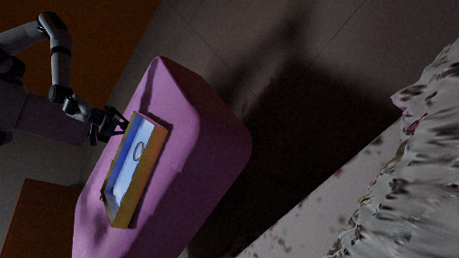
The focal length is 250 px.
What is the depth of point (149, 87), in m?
0.952
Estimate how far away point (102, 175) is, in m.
1.070
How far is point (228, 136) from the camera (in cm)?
66.8
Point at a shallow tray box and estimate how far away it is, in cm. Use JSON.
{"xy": [121, 172], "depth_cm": 89.6}
